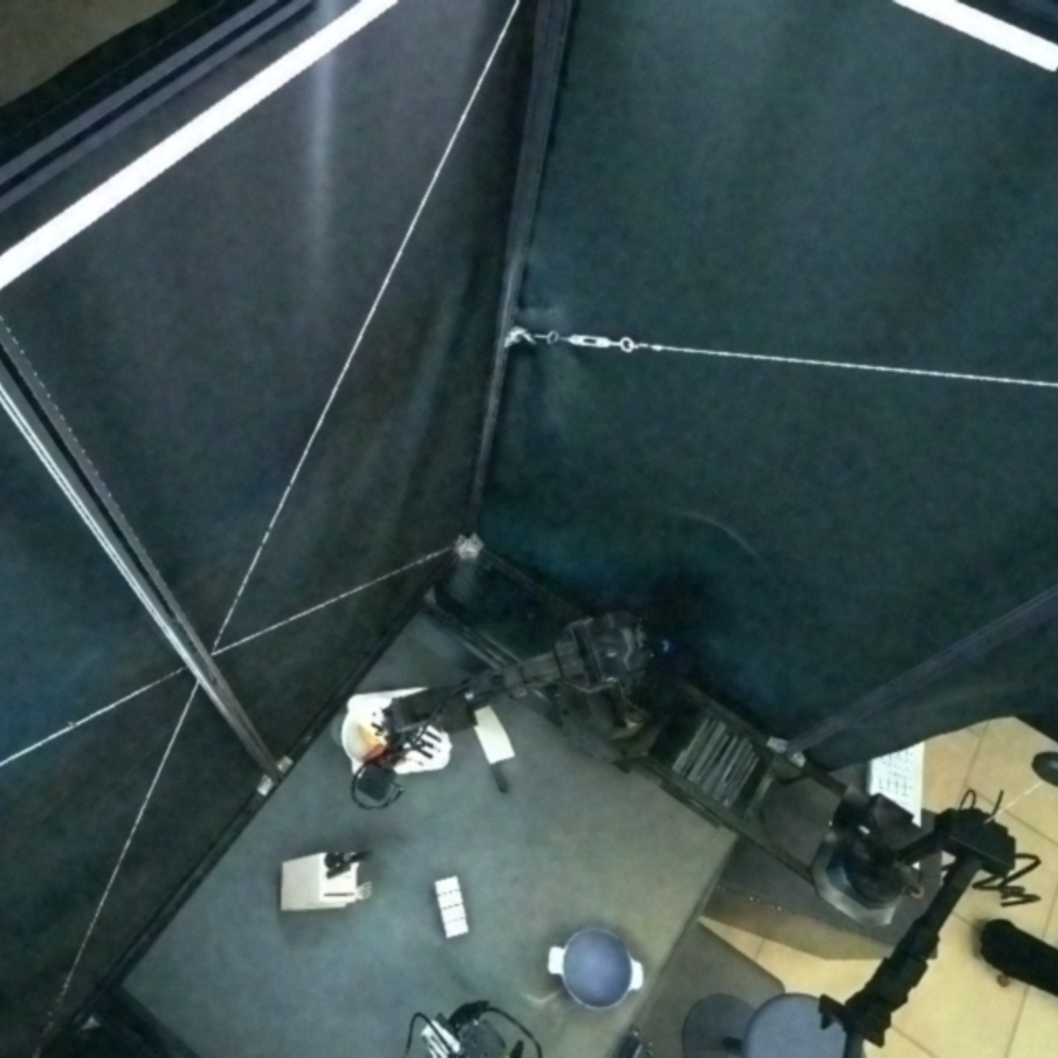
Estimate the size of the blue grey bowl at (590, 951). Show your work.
Physical span ≈ 12.0 cm
Edges: (567, 990), (624, 944)
Apparent span = √((624 − 567)² + (990 − 944)²) = 73 px
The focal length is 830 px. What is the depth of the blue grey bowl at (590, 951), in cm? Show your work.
Distance = focal length × physical span ÷ apparent span = 830 × 12.0 ÷ 73 = 136.4 cm
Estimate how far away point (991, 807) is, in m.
2.364
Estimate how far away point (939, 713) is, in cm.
140.2
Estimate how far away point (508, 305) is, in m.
1.093
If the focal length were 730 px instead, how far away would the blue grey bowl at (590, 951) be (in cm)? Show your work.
Distance = focal length × physical span ÷ apparent span = 730 × 12.0 ÷ 73 = 120.0 cm
